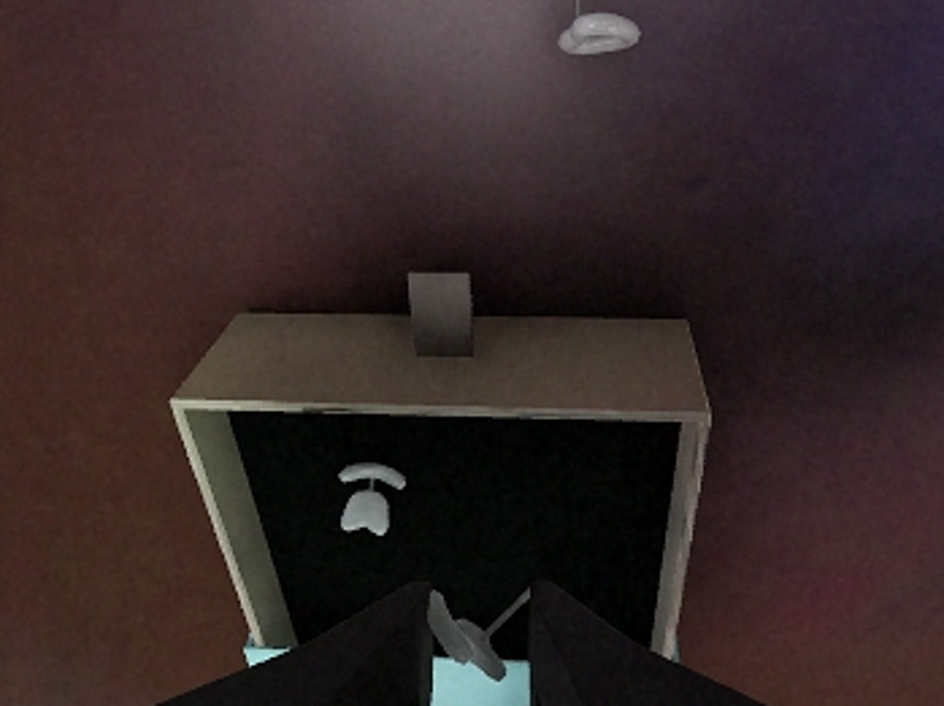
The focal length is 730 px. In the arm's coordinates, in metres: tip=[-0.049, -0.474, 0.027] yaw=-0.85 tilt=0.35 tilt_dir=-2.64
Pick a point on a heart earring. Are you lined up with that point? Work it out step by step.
Heart earring: at (620, 28)
Spot straight below the gripper: (506, 427)
Error right in the image ≈ 0.015 m
Error up in the image ≈ 0.065 m
Image right, in the arm's axes = (cos(yaw), sin(yaw)) = (cos(-0.85), sin(-0.85)) = (0.660, -0.751)
Image up, in the arm's axes = (-sin(yaw), cos(yaw)) = (0.751, 0.660)
Move = error right × image right + error up × image up = 0.015 × (0.660, -0.751) + 0.065 × (0.751, 0.660) = (0.059, 0.032) m
Goal = tip + move = (-0.049, -0.474) + (0.059, 0.032) = (0.010, -0.442) m
Length of the move = √(0.059² + 0.032²) = 0.067 m
Lined up (within 0.02 m)? 0.067 ≥ 0.02, so no
